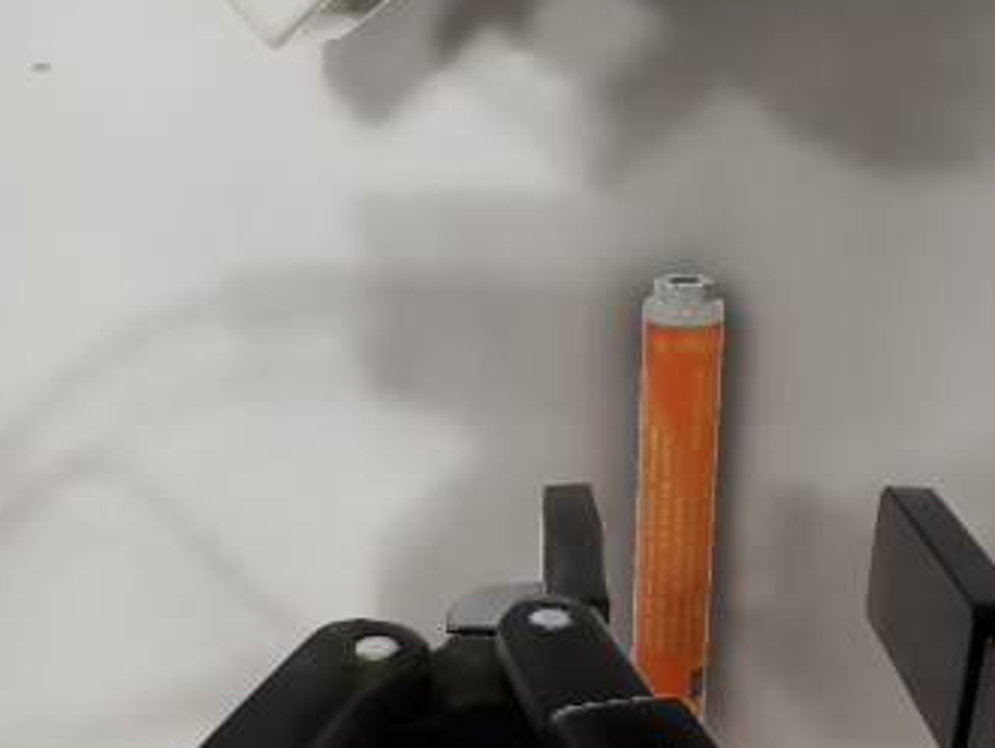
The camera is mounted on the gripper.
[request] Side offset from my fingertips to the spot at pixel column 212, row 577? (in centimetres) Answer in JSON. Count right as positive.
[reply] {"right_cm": -10.0}
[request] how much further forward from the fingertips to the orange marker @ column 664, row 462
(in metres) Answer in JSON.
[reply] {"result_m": 0.063}
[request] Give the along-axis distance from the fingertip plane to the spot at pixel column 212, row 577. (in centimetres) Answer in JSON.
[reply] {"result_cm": 7.6}
